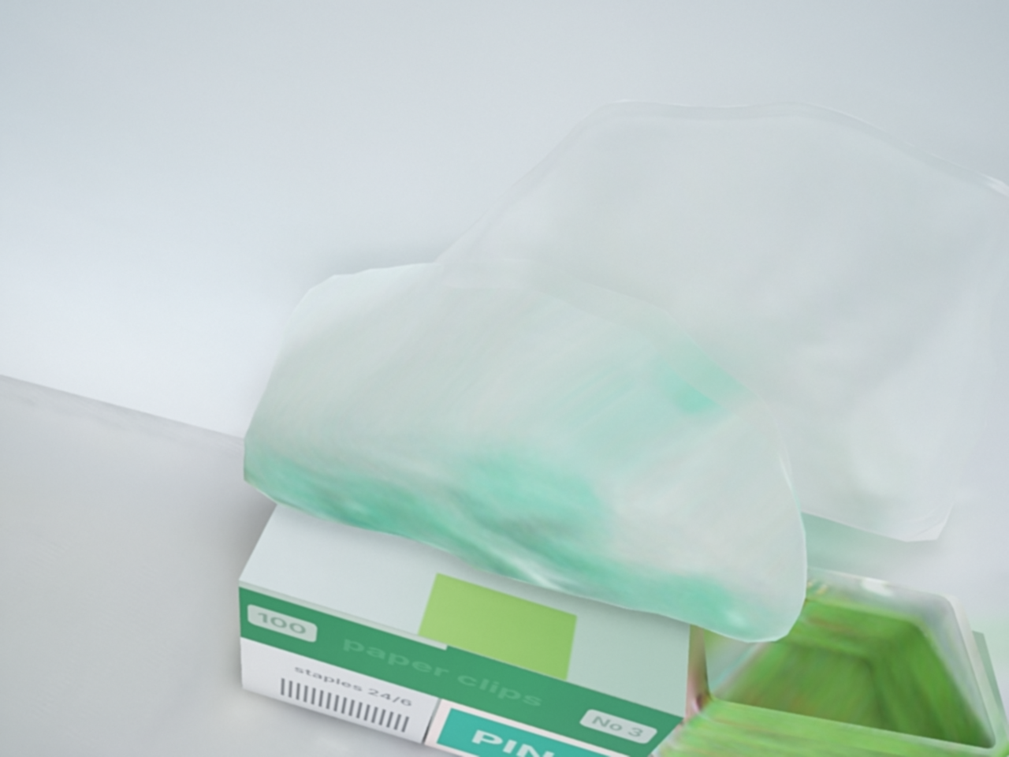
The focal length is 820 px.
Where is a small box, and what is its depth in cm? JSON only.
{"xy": [355, 691], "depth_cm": 36.5}
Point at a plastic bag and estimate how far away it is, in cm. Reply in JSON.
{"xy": [760, 343], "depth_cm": 33.1}
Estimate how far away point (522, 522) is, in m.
0.298
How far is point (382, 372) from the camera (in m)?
0.306
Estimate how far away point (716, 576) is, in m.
0.309
